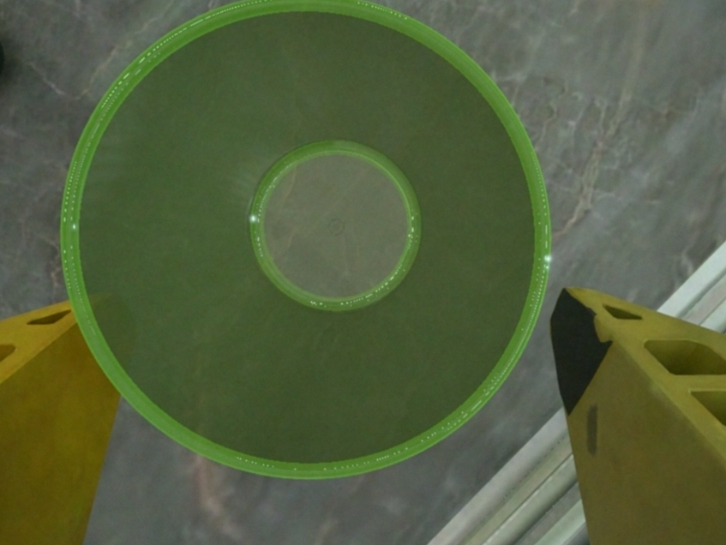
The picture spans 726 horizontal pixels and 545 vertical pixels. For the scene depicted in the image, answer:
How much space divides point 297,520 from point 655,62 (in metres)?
0.219

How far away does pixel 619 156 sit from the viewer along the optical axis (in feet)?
0.547

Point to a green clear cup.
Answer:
[357,168]

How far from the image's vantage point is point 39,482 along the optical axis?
81 mm

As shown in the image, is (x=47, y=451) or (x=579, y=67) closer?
(x=47, y=451)

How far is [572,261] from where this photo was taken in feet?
0.565

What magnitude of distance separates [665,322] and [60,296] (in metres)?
0.187

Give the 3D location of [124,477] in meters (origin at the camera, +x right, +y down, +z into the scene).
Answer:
(-0.090, 0.077, 0.183)

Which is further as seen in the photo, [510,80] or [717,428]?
[510,80]

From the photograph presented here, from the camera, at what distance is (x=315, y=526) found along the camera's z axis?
0.610 feet

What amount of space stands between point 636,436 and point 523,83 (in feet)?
0.434

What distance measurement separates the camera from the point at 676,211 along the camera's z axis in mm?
170

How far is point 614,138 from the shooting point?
166 millimetres

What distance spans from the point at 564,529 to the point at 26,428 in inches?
7.81

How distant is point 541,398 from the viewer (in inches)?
7.07

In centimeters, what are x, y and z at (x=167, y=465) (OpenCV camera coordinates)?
(-7.4, 7.3, 18.2)

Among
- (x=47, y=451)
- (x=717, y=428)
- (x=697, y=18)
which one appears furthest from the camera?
(x=697, y=18)

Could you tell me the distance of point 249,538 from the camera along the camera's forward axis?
18.6cm
